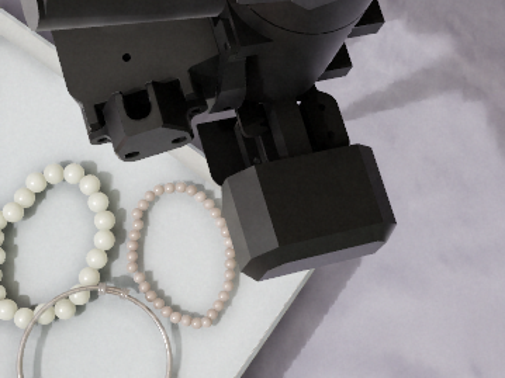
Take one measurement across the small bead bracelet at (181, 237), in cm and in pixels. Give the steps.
Real span ≈ 7.0 cm
Edges: (181, 181), (181, 323)
Span in pixels = 323 - 181 = 142 px
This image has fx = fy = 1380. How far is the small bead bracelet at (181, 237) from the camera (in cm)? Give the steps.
Depth = focal length × real span / span in pixels = 1380 × 7.0 / 142 = 68.0 cm
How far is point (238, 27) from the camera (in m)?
0.492
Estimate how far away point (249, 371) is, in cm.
67.5
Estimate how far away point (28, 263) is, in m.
0.672
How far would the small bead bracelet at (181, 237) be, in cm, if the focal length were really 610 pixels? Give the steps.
Depth = focal length × real span / span in pixels = 610 × 7.0 / 142 = 30.1 cm
